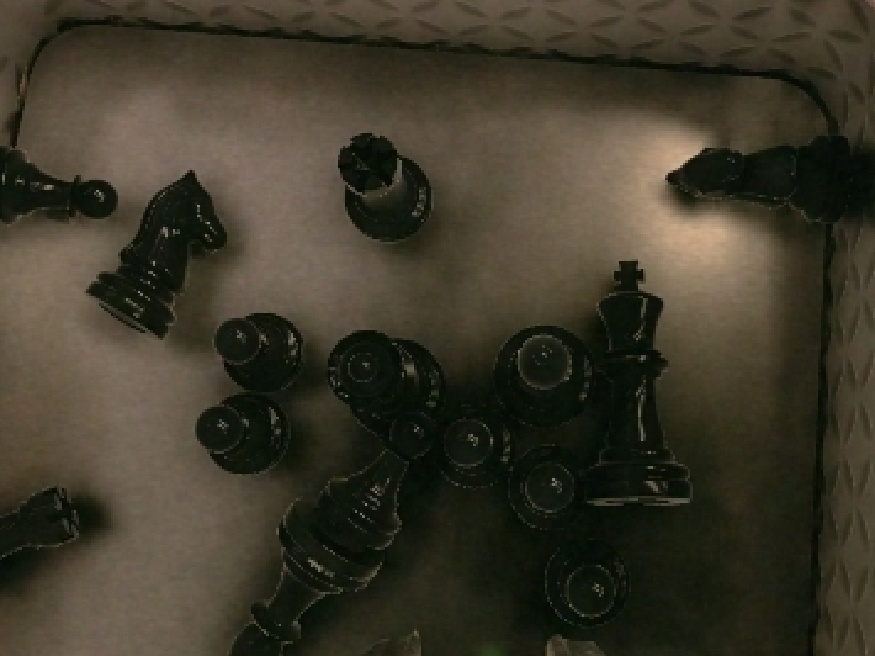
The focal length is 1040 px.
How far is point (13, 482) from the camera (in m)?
0.205
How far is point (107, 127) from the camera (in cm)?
21.9
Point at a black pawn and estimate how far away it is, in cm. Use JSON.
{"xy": [257, 348], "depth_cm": 18.7}
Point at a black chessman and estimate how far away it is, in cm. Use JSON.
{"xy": [780, 183], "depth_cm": 19.5}
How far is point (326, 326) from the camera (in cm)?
20.8
